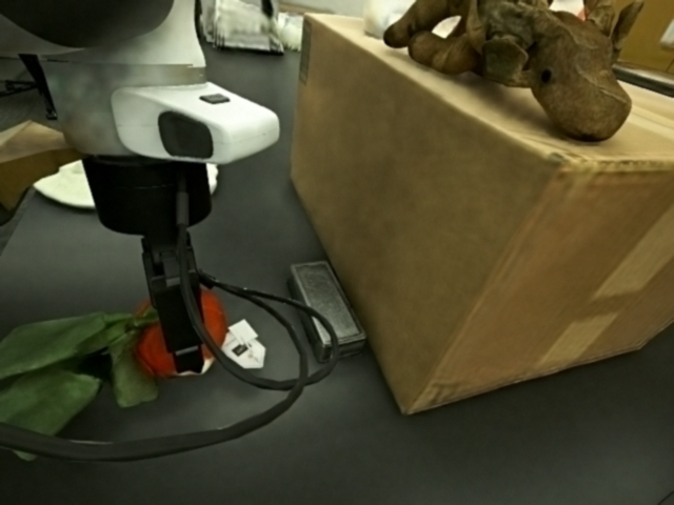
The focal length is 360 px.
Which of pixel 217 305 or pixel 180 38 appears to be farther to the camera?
pixel 217 305

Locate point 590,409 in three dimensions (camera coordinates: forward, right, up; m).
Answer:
(0.381, 0.271, -0.168)

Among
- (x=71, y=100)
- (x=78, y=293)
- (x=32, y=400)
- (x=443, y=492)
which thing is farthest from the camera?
(x=78, y=293)

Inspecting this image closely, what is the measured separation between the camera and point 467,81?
295 mm

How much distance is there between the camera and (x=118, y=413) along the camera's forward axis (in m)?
0.30

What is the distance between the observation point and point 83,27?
128mm

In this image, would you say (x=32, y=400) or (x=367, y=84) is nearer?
(x=32, y=400)

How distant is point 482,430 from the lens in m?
0.34

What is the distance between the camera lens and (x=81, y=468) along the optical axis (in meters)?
0.26

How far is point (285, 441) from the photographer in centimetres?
30.3

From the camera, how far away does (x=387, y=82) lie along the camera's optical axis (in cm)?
31.1

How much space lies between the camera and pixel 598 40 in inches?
7.47

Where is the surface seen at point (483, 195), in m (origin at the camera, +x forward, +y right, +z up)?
(0.219, 0.090, 0.035)

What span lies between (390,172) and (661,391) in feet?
1.38

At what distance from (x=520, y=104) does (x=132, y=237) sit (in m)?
0.46

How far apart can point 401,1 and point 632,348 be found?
0.51m

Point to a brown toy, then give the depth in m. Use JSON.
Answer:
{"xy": [565, 73], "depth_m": 0.194}

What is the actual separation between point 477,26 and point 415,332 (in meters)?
0.24
